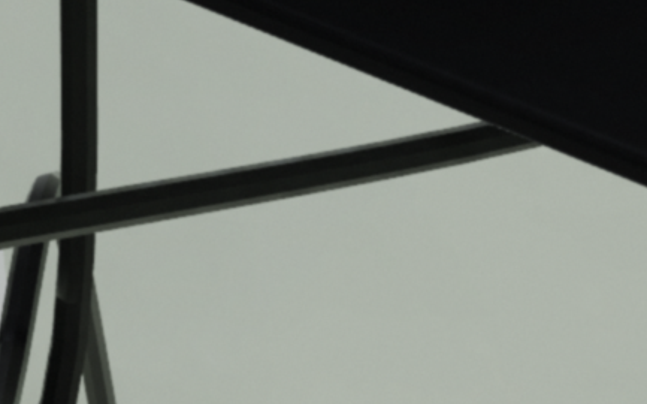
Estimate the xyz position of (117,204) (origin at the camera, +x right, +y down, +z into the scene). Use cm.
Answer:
(-1.9, 0.0, 56.4)

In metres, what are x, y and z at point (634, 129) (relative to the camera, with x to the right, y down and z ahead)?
(0.024, -0.006, 0.481)

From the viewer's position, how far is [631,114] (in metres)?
0.482

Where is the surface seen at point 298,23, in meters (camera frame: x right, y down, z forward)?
(-0.002, -0.014, 0.490)

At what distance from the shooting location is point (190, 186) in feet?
1.883

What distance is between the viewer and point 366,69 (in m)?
0.490

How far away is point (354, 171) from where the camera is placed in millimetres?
596

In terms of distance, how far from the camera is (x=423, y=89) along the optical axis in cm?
48.8

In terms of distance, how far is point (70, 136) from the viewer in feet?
2.030

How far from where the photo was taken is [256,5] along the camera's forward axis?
0.491 m

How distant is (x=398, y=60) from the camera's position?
1.597 ft

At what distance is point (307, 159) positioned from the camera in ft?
1.938
